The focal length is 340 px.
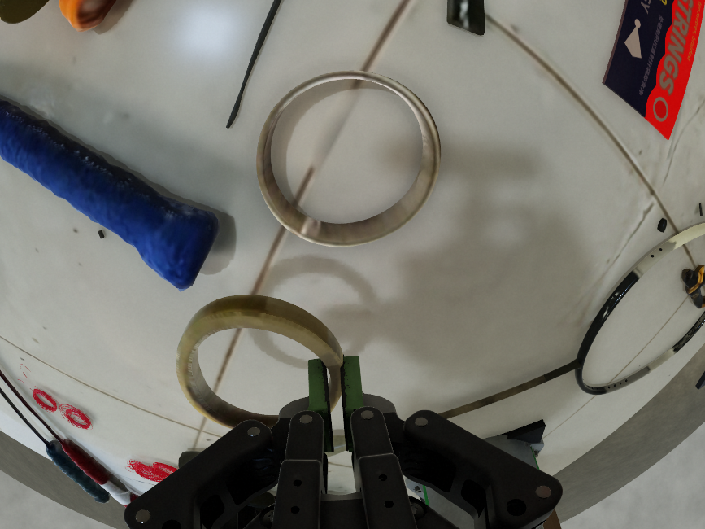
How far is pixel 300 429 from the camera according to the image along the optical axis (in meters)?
0.10

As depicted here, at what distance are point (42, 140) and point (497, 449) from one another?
0.830 feet

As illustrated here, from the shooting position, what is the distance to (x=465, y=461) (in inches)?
3.46

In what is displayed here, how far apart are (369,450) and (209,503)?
60mm

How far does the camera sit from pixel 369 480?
0.261 ft

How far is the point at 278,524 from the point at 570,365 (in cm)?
28.9

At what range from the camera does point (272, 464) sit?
10.1 centimetres

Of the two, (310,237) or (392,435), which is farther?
(310,237)

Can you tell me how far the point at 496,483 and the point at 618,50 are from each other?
227 millimetres

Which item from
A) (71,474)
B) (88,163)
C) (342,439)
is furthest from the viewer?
(71,474)

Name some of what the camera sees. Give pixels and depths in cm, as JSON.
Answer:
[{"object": "beige tape roll", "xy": [427, 170], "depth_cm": 15.7}, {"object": "blue grip racket", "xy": [84, 185], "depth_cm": 13.5}, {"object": "black strip", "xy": [458, 14], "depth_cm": 12.7}, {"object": "dark red racket", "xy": [93, 474], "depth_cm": 34.2}, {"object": "olive-yellow tape roll", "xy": [239, 309], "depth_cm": 12.5}]

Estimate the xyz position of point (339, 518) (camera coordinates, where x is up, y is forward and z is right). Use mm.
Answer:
(-68, 74, -3)

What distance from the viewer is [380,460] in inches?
3.40

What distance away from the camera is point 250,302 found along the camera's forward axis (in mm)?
129

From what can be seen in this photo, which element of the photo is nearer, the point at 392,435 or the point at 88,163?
the point at 392,435

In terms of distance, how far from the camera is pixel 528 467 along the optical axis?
80 millimetres

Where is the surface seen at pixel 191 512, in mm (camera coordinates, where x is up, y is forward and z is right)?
(-68, 69, -45)

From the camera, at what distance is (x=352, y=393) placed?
0.13m
